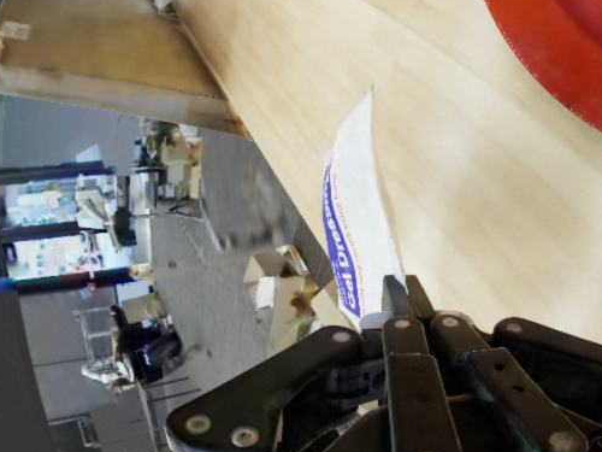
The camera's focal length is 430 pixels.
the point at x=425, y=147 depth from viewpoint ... 298mm
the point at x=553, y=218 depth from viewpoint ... 217mm
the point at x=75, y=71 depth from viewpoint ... 497mm
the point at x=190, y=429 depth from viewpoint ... 77mm
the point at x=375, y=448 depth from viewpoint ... 75mm
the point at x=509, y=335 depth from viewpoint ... 108mm
